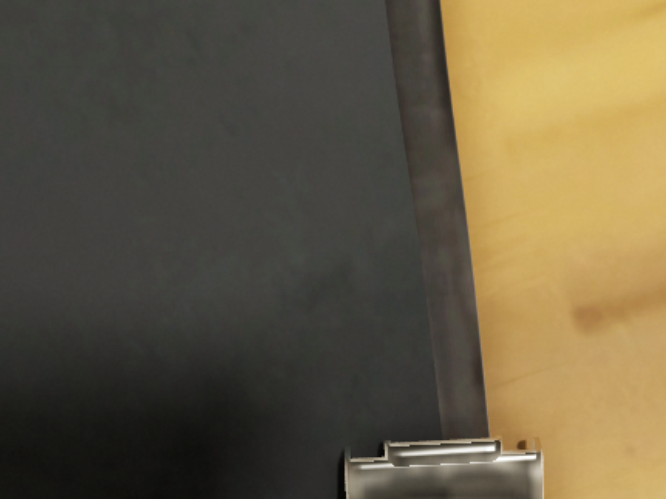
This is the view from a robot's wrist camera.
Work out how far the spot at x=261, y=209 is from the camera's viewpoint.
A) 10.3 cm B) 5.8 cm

A) 10.3 cm

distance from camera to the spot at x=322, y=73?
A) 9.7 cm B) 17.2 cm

A) 9.7 cm

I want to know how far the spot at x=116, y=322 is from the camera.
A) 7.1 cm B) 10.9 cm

B) 10.9 cm

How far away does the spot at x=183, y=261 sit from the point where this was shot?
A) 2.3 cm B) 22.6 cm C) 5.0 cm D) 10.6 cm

D) 10.6 cm

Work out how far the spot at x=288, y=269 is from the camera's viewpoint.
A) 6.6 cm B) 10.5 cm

B) 10.5 cm

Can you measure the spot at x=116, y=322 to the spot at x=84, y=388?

0.9 cm.

